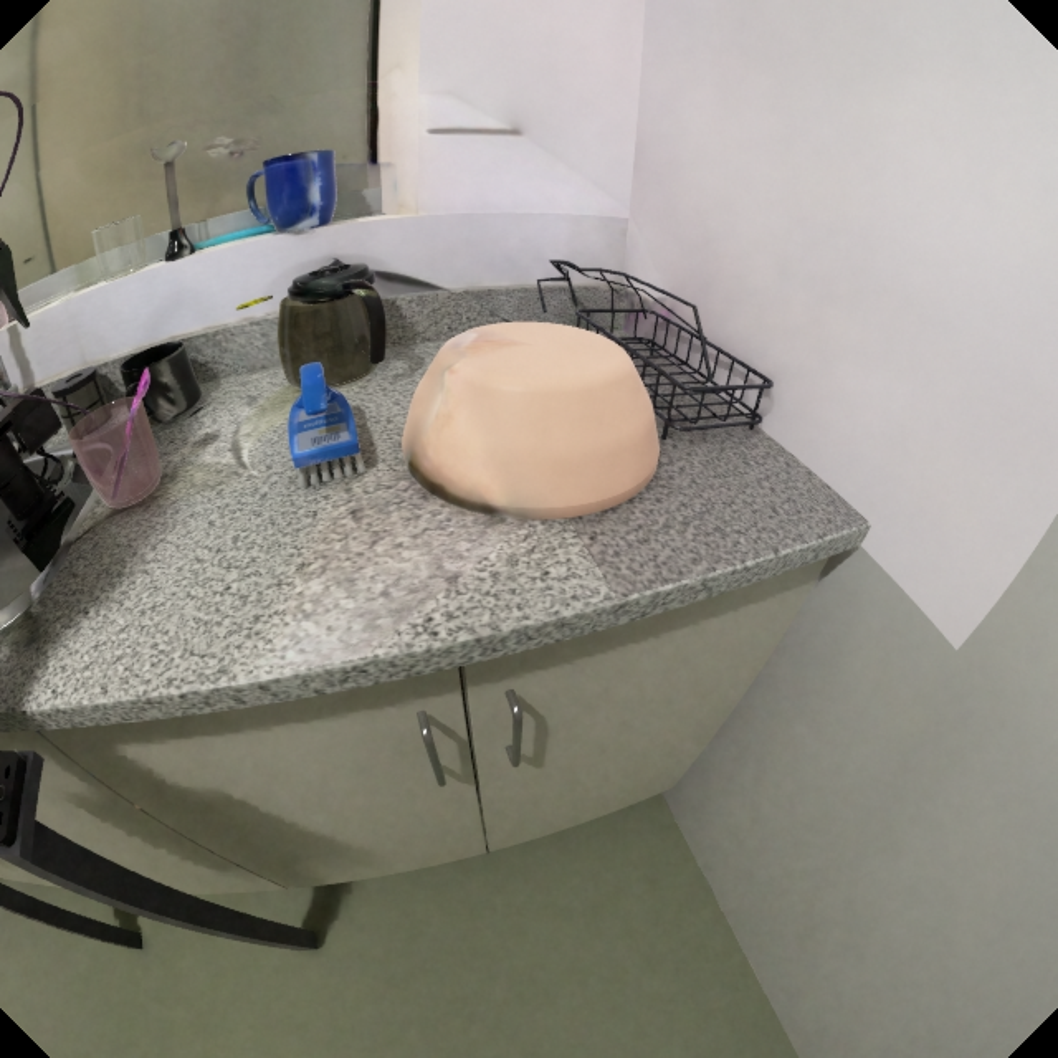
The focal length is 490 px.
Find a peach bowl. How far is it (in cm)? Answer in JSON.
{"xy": [495, 419], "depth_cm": 38.4}
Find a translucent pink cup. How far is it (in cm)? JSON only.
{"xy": [104, 457], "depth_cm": 35.2}
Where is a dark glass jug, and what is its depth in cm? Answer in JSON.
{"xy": [319, 329], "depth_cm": 54.7}
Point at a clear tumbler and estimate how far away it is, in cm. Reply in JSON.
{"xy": [126, 248], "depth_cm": 47.9}
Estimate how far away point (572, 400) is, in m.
0.384
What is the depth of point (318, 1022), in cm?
55.4
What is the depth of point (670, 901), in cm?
81.1
